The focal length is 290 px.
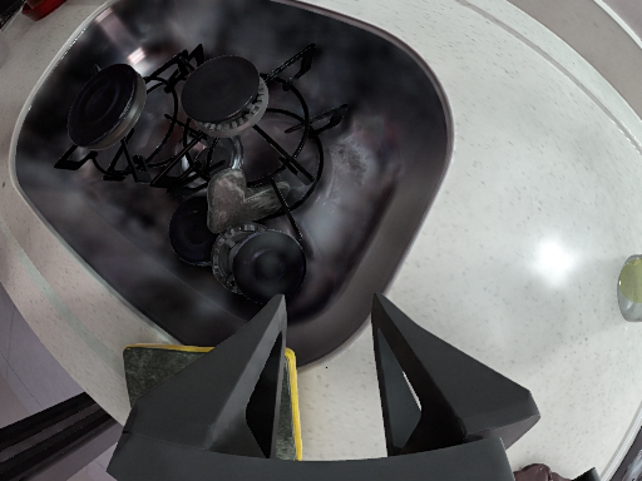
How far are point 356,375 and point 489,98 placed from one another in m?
0.227

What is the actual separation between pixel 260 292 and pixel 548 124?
31.4cm

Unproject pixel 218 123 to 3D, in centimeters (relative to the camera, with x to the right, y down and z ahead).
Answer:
(-8.9, -10.2, 23.1)

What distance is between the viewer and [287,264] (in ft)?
0.956

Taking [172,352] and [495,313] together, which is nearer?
[172,352]

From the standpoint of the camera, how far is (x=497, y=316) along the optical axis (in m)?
0.170

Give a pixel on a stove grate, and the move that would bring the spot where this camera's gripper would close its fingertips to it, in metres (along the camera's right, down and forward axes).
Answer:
(68, 164), offset (-0.308, -0.118, 0.134)

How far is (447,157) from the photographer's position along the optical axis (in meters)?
0.187

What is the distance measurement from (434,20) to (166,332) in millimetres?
336

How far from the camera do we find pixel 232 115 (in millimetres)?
221

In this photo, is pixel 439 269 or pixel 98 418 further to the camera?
pixel 98 418

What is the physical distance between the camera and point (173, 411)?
0.139ft

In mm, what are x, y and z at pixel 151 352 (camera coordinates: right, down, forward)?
(-103, 68, 148)

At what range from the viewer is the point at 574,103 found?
18.7 centimetres

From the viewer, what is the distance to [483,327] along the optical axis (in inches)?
6.65

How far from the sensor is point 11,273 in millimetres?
169

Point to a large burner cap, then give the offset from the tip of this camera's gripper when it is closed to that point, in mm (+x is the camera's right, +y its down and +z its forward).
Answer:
[97, 97], offset (-239, -178, 100)

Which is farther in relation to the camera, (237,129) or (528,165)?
(237,129)

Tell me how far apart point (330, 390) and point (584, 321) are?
0.216 meters
